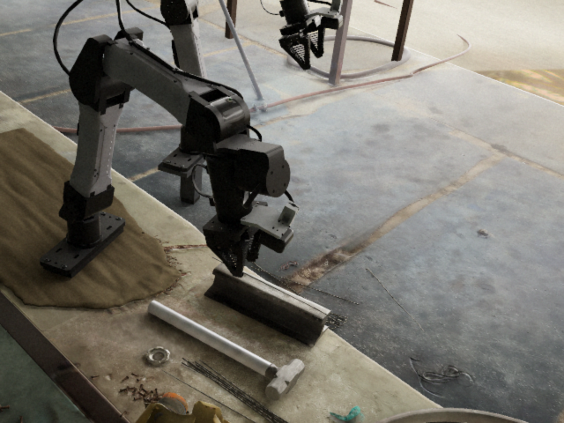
The actual distance between the silver ring @ (152, 351) and the grey metal bar @ (299, 318) is close to 27 centimetres.
The distance between the camera and the sledgehammer @ (293, 370) comes out to 109 centimetres.
The image puts pixel (131, 247) at a depth of 135 centimetres.
The estimated depth of the silver ring @ (152, 351) from the camera is 111 centimetres.
The vector from pixel (152, 338) to the sledgehammer @ (293, 370) has a length of 26 centimetres.
